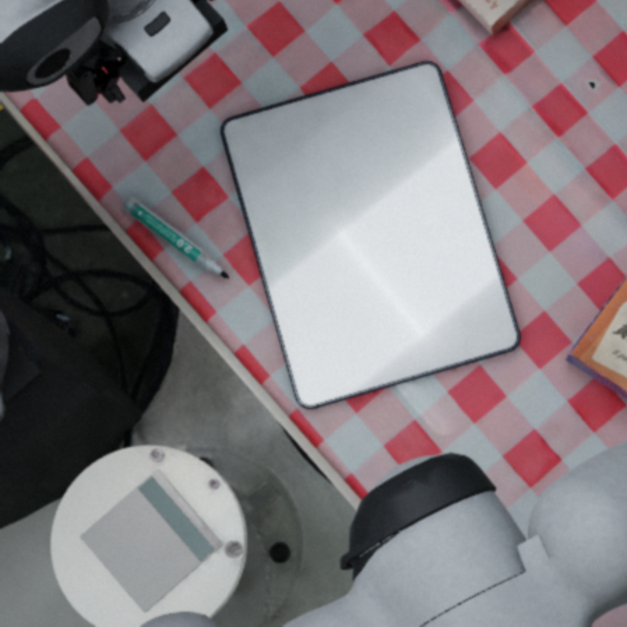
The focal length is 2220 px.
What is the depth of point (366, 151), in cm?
219.7
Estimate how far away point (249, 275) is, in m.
2.186
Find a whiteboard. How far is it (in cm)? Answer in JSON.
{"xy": [432, 295], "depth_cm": 217.4}
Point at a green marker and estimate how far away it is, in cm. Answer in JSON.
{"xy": [137, 212], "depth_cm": 218.3}
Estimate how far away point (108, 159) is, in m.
2.207
